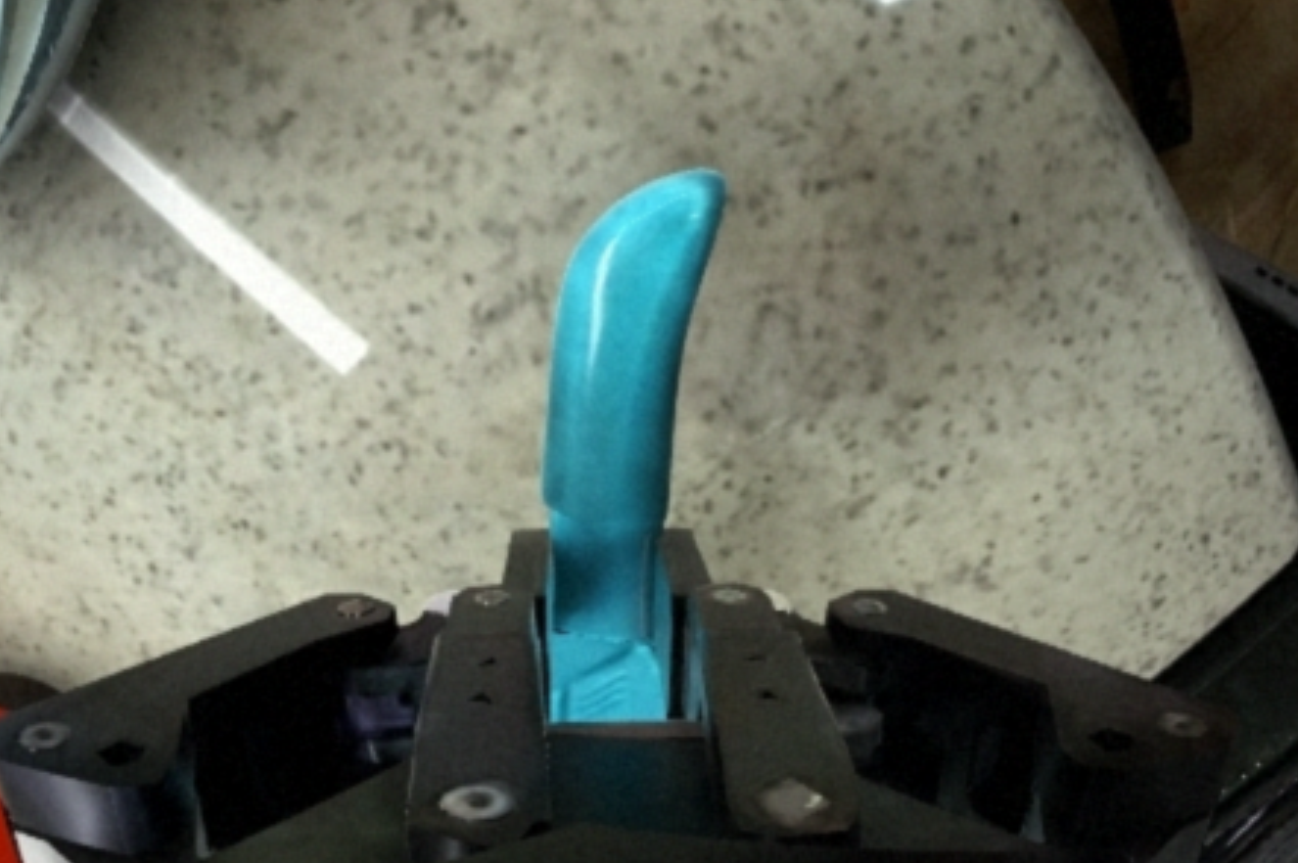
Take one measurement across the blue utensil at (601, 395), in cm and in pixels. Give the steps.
Physical size ≈ 2.0 cm
Edge pixels: (549, 387), (674, 407)
Apparent size = √((674 - 549)² + (407 - 387)²) = 127 px
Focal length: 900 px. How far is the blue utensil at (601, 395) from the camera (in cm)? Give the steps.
Distance from the camera = focal length · physical size / apparent size = 900 · 2.0 / 127 = 14.2 cm
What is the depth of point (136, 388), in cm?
21.4
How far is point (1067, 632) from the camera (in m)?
0.261
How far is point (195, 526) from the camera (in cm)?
23.2
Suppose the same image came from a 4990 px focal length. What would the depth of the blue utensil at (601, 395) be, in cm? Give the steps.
Distance from the camera = focal length · physical size / apparent size = 4990 · 2.0 / 127 = 78.6 cm
